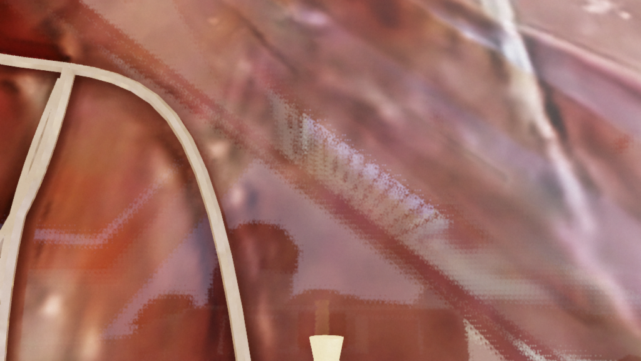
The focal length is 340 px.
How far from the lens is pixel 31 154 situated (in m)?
0.148

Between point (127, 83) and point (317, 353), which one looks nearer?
point (317, 353)

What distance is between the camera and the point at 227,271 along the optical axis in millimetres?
135

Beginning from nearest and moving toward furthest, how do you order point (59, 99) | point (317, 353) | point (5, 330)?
point (317, 353), point (5, 330), point (59, 99)

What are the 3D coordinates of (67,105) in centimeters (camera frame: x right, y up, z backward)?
(-11.9, 3.5, -15.9)

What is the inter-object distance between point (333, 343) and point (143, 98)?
139 millimetres

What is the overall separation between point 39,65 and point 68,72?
0.050 ft

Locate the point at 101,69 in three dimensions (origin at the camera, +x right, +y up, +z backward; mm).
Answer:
(-104, 53, -160)

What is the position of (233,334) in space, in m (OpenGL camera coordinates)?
(-0.033, -0.059, -0.129)

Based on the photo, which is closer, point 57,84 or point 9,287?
point 9,287

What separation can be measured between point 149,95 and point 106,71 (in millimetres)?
25

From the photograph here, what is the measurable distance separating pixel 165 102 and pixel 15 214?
7.6 cm

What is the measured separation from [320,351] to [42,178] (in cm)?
14.7

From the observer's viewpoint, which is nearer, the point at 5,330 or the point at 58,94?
the point at 5,330

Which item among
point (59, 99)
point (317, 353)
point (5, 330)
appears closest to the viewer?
point (317, 353)

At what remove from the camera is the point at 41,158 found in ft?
0.483

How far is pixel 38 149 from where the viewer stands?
148 mm

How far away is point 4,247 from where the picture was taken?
0.450ft

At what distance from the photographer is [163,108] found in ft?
0.505

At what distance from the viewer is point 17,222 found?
141 millimetres

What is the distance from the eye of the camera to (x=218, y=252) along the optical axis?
13.7 cm

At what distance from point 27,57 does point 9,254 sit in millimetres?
92

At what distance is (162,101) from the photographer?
0.156 metres
